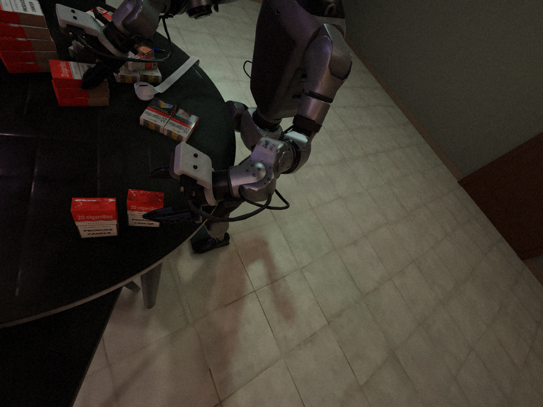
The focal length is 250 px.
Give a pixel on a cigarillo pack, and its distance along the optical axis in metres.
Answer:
(75, 71), 0.510 metres

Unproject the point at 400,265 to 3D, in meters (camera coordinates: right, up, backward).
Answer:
(0.936, -0.449, -1.797)

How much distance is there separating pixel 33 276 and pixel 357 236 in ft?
5.623

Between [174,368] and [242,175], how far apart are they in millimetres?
994

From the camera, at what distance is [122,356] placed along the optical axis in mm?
944

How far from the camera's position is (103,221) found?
0.398 m

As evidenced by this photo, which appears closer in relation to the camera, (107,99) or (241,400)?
(107,99)

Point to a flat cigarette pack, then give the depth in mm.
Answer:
(155, 116), 596 mm

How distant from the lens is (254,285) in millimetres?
1291

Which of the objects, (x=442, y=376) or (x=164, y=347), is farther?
(x=442, y=376)

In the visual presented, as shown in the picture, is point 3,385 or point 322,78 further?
point 3,385

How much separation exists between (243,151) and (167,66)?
3.296 feet

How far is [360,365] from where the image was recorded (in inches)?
51.23

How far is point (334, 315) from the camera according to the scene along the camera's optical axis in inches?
54.62

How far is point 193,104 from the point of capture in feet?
2.327

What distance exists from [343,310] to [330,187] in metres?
0.893

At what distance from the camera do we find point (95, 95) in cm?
54.7

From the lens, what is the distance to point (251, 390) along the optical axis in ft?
3.458

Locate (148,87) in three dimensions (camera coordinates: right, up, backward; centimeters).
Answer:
(-30.5, 28.7, -61.3)
